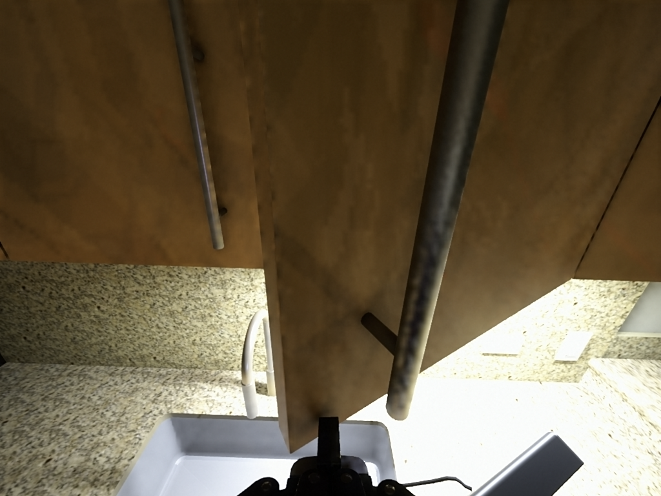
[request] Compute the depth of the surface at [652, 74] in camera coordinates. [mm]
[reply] 220 mm
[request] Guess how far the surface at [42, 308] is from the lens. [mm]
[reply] 778 mm
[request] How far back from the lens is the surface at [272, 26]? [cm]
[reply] 6.8 cm
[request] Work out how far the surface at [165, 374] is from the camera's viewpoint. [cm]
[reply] 85.4 cm
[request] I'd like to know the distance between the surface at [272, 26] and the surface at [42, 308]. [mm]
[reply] 1150 mm
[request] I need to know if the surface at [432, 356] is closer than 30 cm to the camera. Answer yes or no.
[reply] yes
